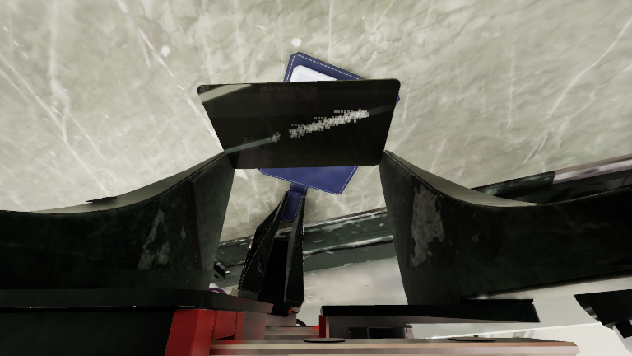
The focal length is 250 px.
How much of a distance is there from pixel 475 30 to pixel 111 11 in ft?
0.943

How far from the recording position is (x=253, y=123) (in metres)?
0.121

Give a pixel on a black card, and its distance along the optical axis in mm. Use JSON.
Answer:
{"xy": [338, 136], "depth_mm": 128}

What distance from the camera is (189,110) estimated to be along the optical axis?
0.829 feet

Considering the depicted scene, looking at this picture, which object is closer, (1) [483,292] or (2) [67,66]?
(1) [483,292]

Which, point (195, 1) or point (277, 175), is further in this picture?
point (277, 175)

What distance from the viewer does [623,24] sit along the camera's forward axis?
19.7 centimetres

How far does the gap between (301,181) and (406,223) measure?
0.207m

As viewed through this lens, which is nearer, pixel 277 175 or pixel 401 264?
pixel 401 264

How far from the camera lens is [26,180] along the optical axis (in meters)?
0.322

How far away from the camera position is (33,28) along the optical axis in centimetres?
20.8

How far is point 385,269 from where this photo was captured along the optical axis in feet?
1.430

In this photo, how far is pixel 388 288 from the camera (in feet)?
1.584

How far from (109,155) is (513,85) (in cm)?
42.4

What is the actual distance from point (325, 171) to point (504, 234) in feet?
0.803

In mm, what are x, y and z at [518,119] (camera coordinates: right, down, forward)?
(201, -58, 251)

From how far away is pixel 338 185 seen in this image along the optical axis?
31.1 centimetres

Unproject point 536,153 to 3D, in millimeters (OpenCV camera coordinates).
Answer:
(241, -27, 277)
